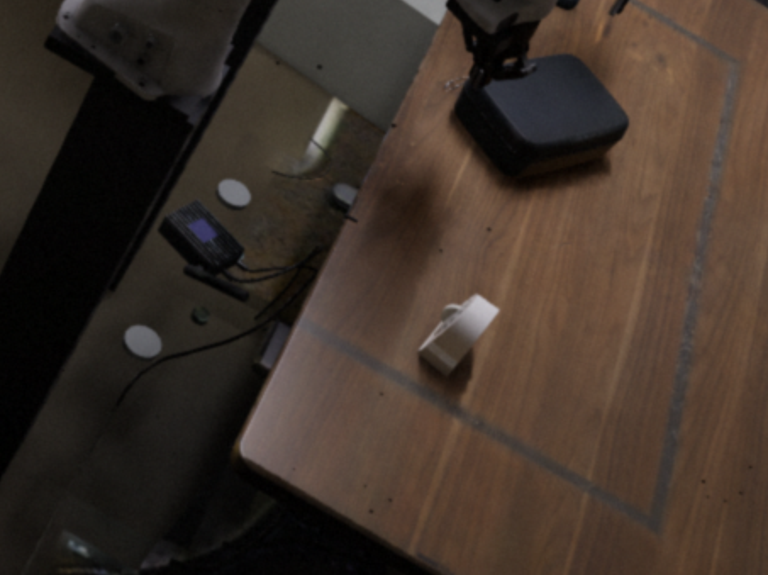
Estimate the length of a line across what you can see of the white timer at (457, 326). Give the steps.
Physical size ≈ 9.9 cm
Opposite edges: (430, 362), (481, 298)
Apparent size = √((481 - 430)² + (362 - 298)²) = 82 px
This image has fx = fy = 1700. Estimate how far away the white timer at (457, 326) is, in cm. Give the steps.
Distance = focal length · physical size / apparent size = 1700 · 9.9 / 82 = 205.2 cm
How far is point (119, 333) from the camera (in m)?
3.025
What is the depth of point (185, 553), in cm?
273.3
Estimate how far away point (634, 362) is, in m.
2.176
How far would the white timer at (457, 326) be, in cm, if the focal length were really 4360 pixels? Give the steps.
Distance = focal length · physical size / apparent size = 4360 · 9.9 / 82 = 526.4 cm
